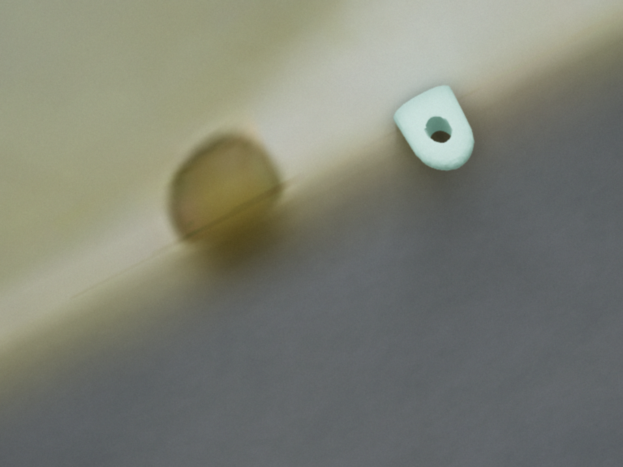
- depth of the spot at (471, 138)
A: 53.0 cm
B: 84.1 cm
C: 133.5 cm
D: 212.0 cm
- A: 53.0 cm
- Let me know the depth of the spot at (440, 149).
A: 24.3 cm
B: 114.7 cm
C: 52.8 cm
- C: 52.8 cm
- Depth to the spot at (416, 126), please.
A: 53.5 cm
B: 23.2 cm
C: 15.3 cm
D: 35.2 cm
- A: 53.5 cm
- Let me know the depth of the spot at (444, 85).
A: 54.2 cm
B: 111.8 cm
- A: 54.2 cm
- Distance, the spot at (444, 85) to the spot at (440, 149)?
- 2.5 cm.
- How far off is the spot at (407, 136) from the spot at (471, 138)?
- 1.9 cm.
